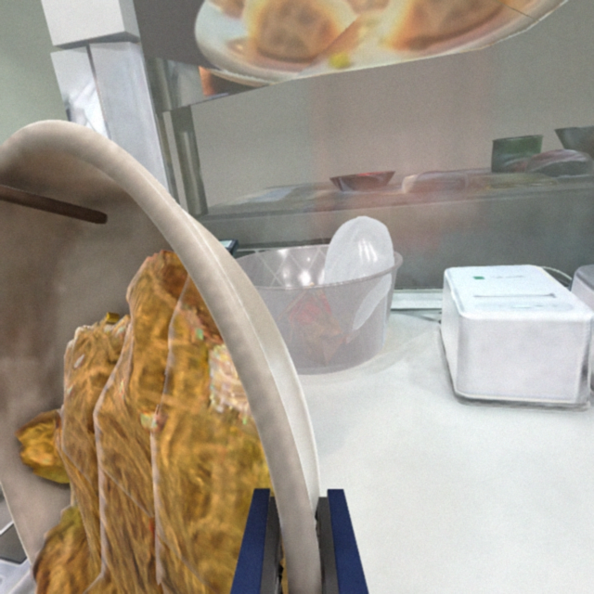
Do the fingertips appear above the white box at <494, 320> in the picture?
No.
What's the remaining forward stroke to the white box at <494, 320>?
25.2 centimeters.
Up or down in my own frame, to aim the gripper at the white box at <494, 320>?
Down.
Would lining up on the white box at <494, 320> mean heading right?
Yes.
